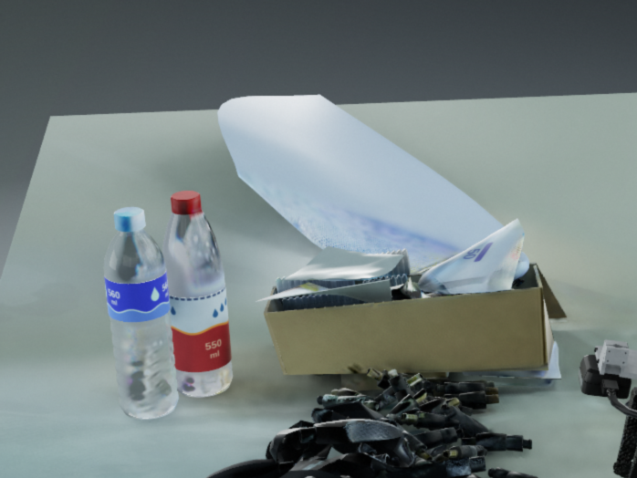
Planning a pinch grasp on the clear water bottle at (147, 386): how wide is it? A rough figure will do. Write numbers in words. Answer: six centimetres
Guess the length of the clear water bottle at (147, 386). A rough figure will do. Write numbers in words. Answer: twenty centimetres
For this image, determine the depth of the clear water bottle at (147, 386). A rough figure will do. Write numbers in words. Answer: two hundred thirteen centimetres
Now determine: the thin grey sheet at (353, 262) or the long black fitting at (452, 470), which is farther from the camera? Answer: the thin grey sheet
